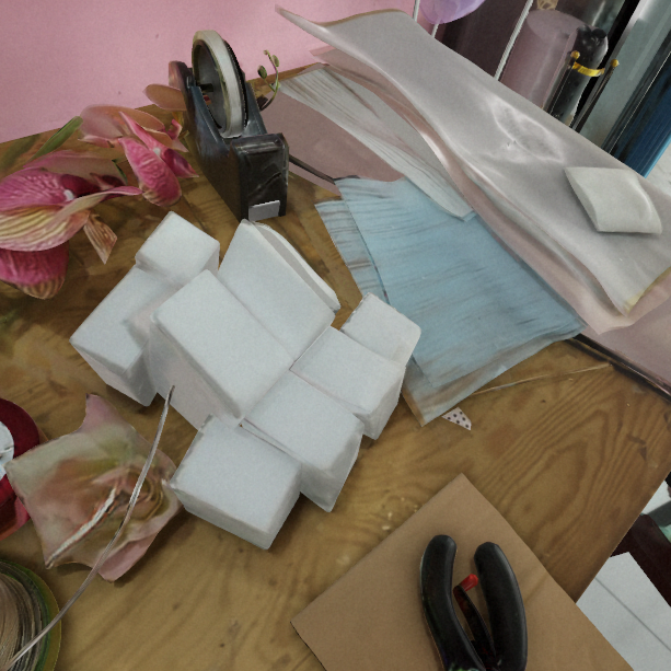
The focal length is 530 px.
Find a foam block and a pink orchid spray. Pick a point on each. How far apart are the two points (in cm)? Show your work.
Foam block: pixel (223, 336), depth: about 29.5 cm
Pink orchid spray: pixel (26, 243), depth: about 33.3 cm
Offset across the image: about 14.8 cm
Depth offset = 33.3 - 29.5 = 3.8 cm
Straight-line distance = sqrt(offset across the image^2 + depth offset^2) = sqrt(14.8^2 + 3.8^2) = 15.3 cm
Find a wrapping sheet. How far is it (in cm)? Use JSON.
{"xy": [446, 94], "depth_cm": 58.7}
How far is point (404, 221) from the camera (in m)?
0.483
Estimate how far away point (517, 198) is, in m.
0.516
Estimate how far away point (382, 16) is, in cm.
70.9
